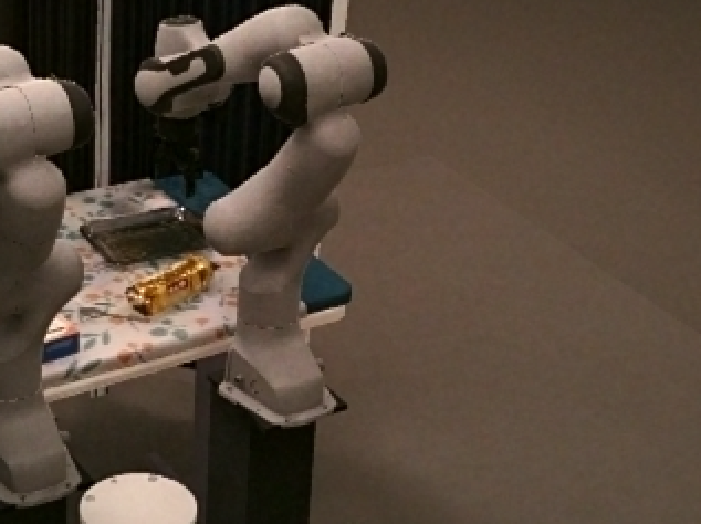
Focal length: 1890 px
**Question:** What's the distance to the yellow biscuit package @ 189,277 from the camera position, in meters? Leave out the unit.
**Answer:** 3.62

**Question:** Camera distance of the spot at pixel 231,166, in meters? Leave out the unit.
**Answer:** 4.28

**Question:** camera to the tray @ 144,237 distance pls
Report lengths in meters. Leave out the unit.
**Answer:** 3.86

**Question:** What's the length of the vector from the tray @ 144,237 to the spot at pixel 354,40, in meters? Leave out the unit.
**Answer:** 0.98

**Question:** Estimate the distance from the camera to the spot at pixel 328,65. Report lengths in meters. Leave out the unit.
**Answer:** 2.96

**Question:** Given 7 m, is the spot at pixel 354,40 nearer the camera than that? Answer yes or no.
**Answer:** yes

